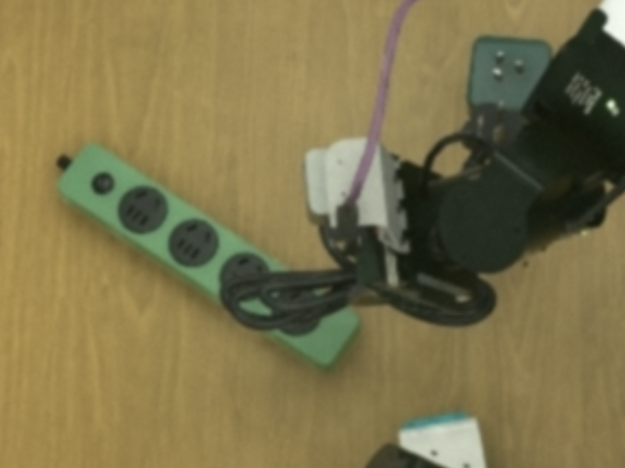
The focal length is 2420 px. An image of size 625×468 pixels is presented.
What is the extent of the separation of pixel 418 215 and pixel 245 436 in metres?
0.28

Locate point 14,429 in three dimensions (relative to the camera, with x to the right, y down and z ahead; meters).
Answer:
(-0.212, 0.139, 1.718)

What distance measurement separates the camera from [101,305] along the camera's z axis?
174.2 centimetres

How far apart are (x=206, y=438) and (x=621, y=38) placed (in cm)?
46.7

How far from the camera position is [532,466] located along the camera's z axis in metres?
1.68

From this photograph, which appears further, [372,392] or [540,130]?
[372,392]

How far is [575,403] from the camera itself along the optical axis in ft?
5.54

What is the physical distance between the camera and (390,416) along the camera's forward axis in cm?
169.8

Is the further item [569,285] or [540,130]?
[569,285]

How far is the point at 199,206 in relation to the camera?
1.76m

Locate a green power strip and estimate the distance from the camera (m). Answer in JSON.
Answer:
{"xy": [112, 200], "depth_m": 1.737}

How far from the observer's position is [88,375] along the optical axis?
5.664 feet

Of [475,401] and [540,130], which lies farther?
[475,401]

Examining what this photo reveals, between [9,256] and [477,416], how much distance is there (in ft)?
1.18

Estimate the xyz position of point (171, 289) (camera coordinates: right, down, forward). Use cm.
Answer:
(-10.2, 4.0, 174.2)

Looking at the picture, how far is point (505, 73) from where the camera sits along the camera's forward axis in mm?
1713

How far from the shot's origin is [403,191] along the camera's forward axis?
1499 millimetres

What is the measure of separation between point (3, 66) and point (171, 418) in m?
0.30
